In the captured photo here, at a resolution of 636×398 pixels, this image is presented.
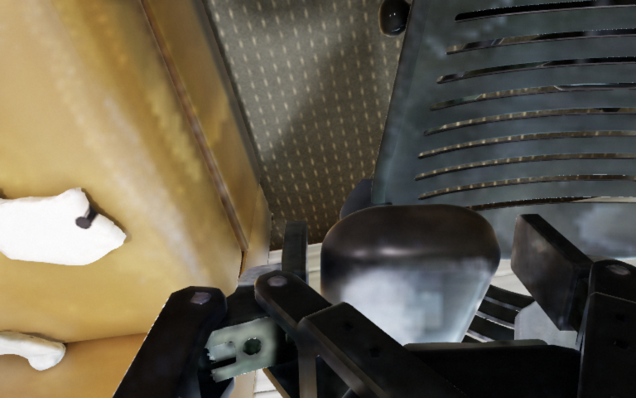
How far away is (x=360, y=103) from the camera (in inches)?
36.01

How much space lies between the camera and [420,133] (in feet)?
1.388

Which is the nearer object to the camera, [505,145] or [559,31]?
[559,31]

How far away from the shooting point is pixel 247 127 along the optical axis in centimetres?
94.3

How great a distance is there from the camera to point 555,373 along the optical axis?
0.088 metres

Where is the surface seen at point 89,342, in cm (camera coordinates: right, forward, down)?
(-31.3, 64.3, 19.5)

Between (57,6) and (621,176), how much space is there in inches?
42.99

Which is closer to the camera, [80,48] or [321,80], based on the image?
[80,48]

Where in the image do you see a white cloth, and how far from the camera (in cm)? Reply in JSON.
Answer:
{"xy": [23, 220], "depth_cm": 46.2}

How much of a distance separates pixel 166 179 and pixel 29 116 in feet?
0.461

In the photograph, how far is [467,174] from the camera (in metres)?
0.475

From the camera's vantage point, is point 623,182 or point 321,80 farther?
point 321,80

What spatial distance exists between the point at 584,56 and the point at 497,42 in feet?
0.981

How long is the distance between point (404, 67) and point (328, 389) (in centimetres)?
31.5

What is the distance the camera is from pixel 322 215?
1.082 m

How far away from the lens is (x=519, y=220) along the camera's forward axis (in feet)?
0.520

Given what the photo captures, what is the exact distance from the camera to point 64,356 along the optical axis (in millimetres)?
633

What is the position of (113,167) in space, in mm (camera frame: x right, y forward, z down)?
(-206, 474, -32)
